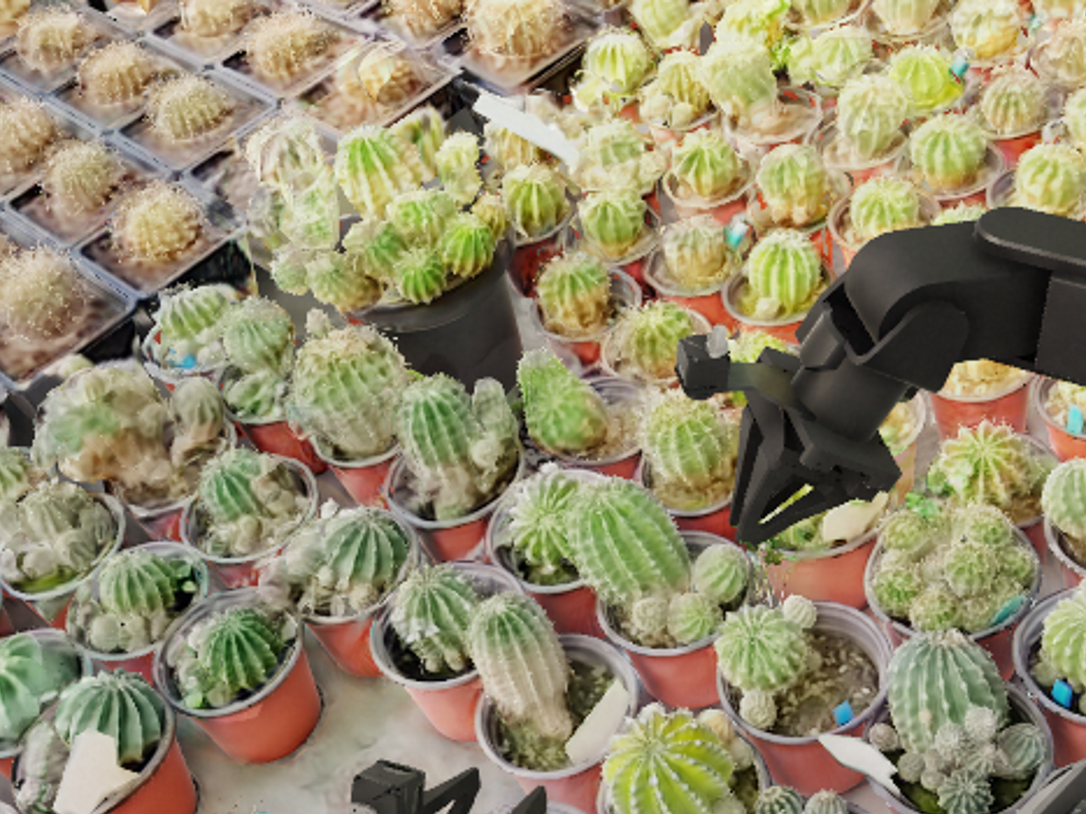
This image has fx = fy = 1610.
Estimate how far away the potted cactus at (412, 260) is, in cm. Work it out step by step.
Physical span ≈ 19.7 cm
Opposite edges: (272, 255), (508, 265)
Apparent span = √((508 - 272)² + (265 - 255)²) = 236 px
Depth = focal length · physical span / apparent span = 1610 · 19.7 / 236 = 134.4 cm
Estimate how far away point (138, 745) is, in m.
1.144
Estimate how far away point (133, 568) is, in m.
1.244
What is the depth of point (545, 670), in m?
1.096
